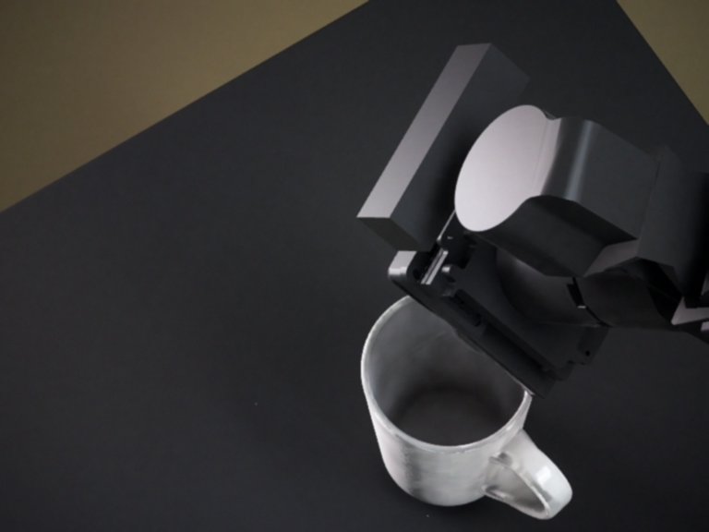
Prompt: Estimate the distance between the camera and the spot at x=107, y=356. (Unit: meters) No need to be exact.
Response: approximately 1.4 meters

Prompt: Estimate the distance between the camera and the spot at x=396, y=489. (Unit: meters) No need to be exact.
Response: approximately 1.4 meters

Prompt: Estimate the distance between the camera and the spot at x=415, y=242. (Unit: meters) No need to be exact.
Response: approximately 1.1 meters

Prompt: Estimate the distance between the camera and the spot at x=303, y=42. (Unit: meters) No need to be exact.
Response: approximately 1.5 meters

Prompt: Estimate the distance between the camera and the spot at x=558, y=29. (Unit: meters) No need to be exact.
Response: approximately 1.5 meters

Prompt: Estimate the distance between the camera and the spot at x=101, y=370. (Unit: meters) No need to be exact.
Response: approximately 1.4 meters

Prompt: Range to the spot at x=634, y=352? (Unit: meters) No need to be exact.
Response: approximately 1.4 meters

